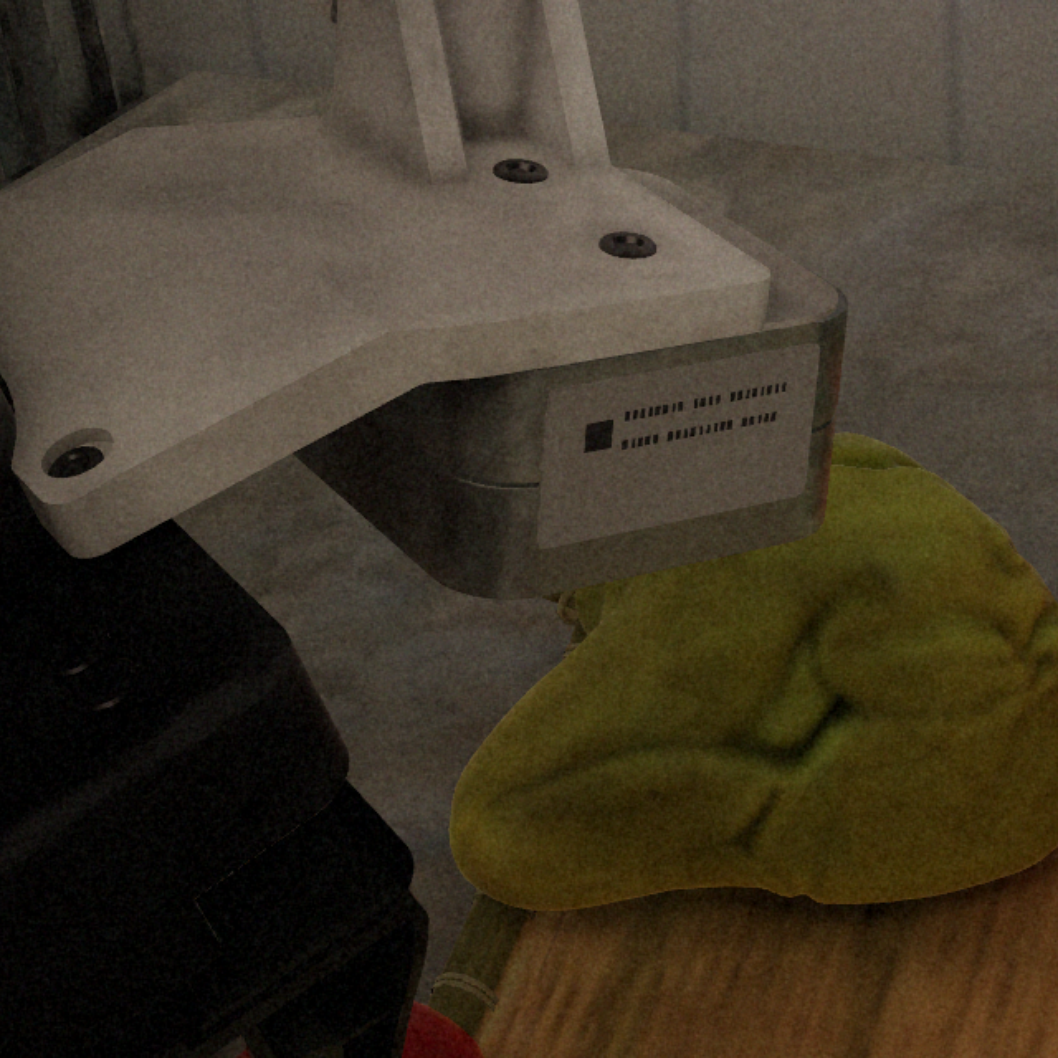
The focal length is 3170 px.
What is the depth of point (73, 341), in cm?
27.6
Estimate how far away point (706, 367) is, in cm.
28.4
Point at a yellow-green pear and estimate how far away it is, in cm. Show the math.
Location: (918, 667)
Edge pixels: (509, 905), (1044, 582)
Apparent size = sqrt((1044 - 509)^2 + (905 - 582)^2) = 625 px
Real size ≈ 8.8 cm
Distance from the camera = focal length * real size / apparent size = 3170 * 8.8 / 625 = 44.6 cm
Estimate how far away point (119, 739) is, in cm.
24.5
